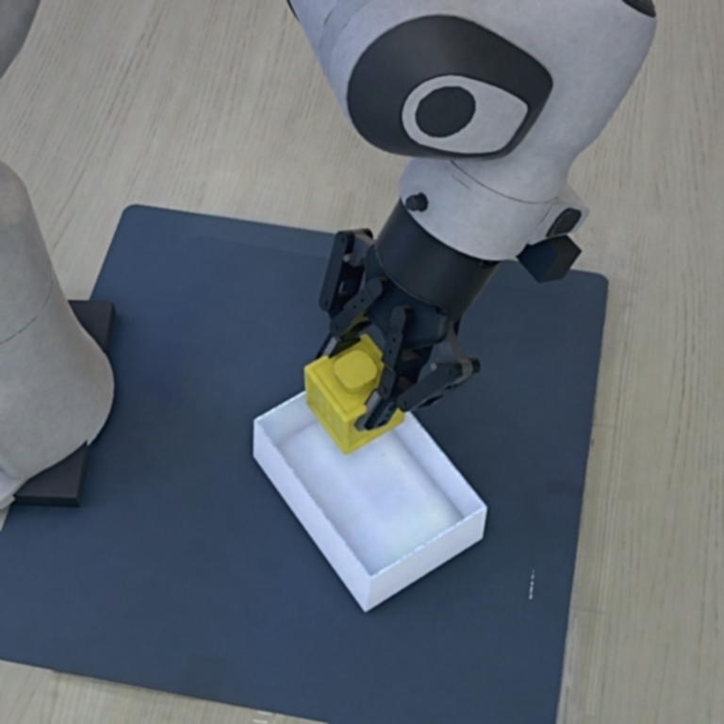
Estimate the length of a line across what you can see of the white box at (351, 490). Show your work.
Real size ≈ 10.7 cm
Endpoints: (303, 525), (428, 435)
Apparent size = √((428 − 303)² + (525 − 435)²) = 154 px
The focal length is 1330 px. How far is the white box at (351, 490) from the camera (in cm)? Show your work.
Depth = focal length × real size ÷ apparent size = 1330 × 10.7 ÷ 154 = 92.4 cm
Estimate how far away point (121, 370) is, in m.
1.011
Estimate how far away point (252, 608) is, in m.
0.904
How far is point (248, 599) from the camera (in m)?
0.908
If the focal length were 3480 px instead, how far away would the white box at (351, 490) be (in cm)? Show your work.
Depth = focal length × real size ÷ apparent size = 3480 × 10.7 ÷ 154 = 241.8 cm
